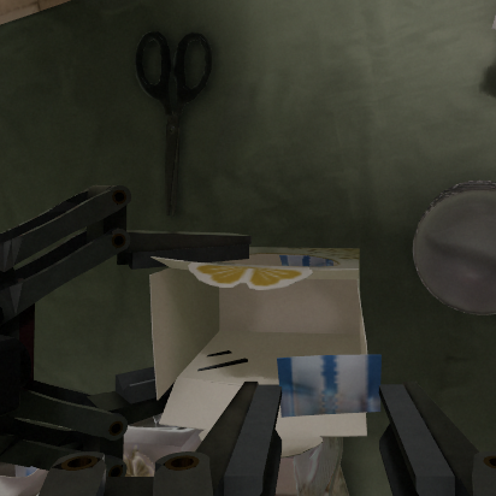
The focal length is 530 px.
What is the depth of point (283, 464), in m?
0.377
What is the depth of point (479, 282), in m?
0.360
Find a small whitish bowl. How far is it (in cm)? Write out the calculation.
Position in the image: (450, 244)
Edges: (481, 187), (481, 315)
Span in pixels = 315 - 187 = 128 px
Actual span ≈ 8.2 cm
Depth = focal length * actual span / span in pixels = 530 * 8.2 / 128 = 34.0 cm
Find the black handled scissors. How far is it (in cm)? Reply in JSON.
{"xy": [160, 95], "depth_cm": 45.0}
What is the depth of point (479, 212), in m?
0.358
